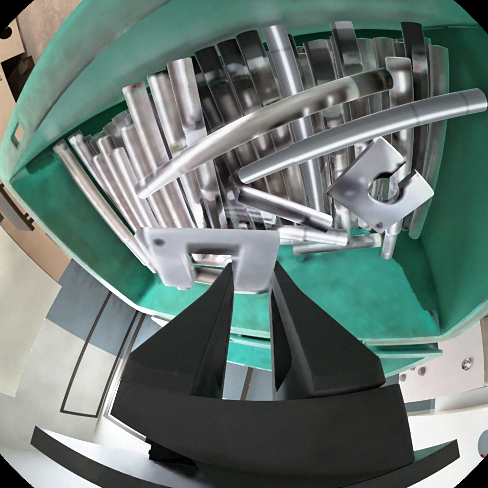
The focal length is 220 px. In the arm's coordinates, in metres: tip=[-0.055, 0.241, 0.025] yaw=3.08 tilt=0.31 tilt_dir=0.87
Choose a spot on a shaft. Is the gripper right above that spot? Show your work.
Shaft: pixel (322, 67)
Spot straight below the gripper: (268, 207)
Offset right in the picture ≈ 0.019 m
Offset up in the picture ≈ 0.092 m
Picture right, in the arm's axes = (cos(yaw), sin(yaw)) = (cos(3.08), sin(3.08)) = (-0.998, 0.062)
Picture up, in the arm's axes = (-sin(yaw), cos(yaw)) = (-0.062, -0.998)
Move = offset right × picture right + offset up × picture up = 0.019 × (-0.998, 0.062) + 0.092 × (-0.062, -0.998) = (-0.025, -0.091) m
Target = tip + move = (-0.055, 0.241) + (-0.025, -0.091) = (-0.080, 0.150) m
Distance to move = √((-0.025)² + (-0.091)²) = 0.094 m
Lined up (within 0.02 m)? 0.094 ≥ 0.02, so no
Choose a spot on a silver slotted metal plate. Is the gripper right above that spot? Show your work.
Silver slotted metal plate: pixel (410, 189)
Spot straight below the gripper: (268, 207)
Offset right in the picture ≈ 0.079 m
Offset up in the picture ≈ 0.045 m
Picture right, in the arm's axes = (cos(yaw), sin(yaw)) = (cos(3.08), sin(3.08)) = (-0.998, 0.062)
Picture up, in the arm's axes = (-sin(yaw), cos(yaw)) = (-0.062, -0.998)
Move = offset right × picture right + offset up × picture up = 0.079 × (-0.998, 0.062) + 0.045 × (-0.062, -0.998) = (-0.082, -0.040) m
Target = tip + move = (-0.055, 0.241) + (-0.082, -0.040) = (-0.137, 0.201) m
Distance to move = √((-0.082)² + (-0.040)²) = 0.091 m
Lined up (within 0.02 m)? 0.091 ≥ 0.02, so no
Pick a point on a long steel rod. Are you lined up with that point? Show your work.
Long steel rod: pixel (334, 139)
Spot straight below the gripper: (268, 207)
Offset right in the picture ≈ 0.028 m
Offset up in the picture ≈ 0.062 m
Picture right, in the arm's axes = (cos(yaw), sin(yaw)) = (cos(3.08), sin(3.08)) = (-0.998, 0.062)
Picture up, in the arm's axes = (-sin(yaw), cos(yaw)) = (-0.062, -0.998)
Move = offset right × picture right + offset up × picture up = 0.028 × (-0.998, 0.062) + 0.062 × (-0.062, -0.998) = (-0.032, -0.060) m
Target = tip + move = (-0.055, 0.241) + (-0.032, -0.060) = (-0.087, 0.181) m
Distance to move = √((-0.032)² + (-0.060)²) = 0.068 m
Lined up (within 0.02 m)? 0.068 ≥ 0.02, so no
